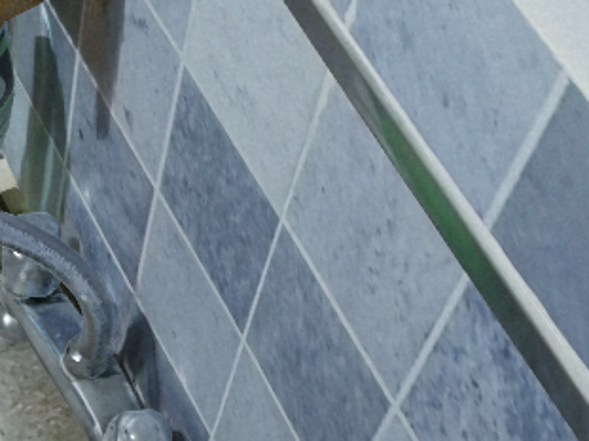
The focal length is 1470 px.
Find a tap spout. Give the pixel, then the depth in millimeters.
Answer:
(72, 271), 857 millimeters

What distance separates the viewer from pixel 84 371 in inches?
37.83

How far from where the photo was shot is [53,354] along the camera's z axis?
980 millimetres

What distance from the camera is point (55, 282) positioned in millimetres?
988

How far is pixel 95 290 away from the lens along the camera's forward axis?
88.5cm

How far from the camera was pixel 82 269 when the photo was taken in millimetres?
865
